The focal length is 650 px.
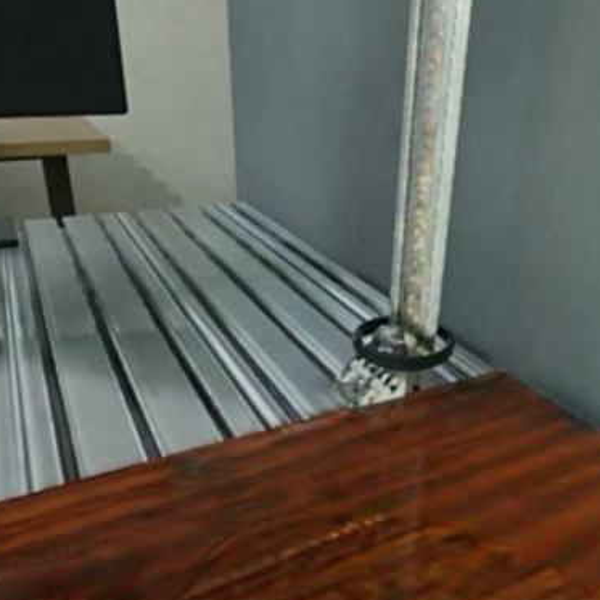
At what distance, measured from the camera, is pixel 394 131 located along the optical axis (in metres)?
0.531

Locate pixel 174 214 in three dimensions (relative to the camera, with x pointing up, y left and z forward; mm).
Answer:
(98, 146, 784)

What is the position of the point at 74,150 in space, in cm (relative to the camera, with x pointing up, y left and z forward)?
(31.5, 47.8, 144.8)

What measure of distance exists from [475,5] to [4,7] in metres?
0.458

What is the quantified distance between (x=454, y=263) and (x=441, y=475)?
21.2cm

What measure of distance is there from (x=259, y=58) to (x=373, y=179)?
0.287 metres

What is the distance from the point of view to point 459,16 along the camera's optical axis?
315 millimetres

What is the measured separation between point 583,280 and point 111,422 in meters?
0.279

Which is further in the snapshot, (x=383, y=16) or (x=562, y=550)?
(x=383, y=16)

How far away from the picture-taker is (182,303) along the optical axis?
0.522 metres

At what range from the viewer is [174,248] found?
0.658 m

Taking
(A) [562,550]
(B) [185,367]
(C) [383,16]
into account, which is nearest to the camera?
(A) [562,550]

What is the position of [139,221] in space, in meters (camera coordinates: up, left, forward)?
(0.092, 0.190, 0.793)

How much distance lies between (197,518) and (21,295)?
0.328 metres

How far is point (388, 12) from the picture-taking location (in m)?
0.517

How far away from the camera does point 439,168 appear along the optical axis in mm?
345

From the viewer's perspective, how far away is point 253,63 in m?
0.796

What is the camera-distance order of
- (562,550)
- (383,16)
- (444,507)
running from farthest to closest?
1. (383,16)
2. (444,507)
3. (562,550)

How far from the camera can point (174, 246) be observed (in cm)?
66.3

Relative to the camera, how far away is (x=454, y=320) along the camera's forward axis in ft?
1.609

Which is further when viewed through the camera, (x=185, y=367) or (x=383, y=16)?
(x=383, y=16)

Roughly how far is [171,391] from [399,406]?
136mm
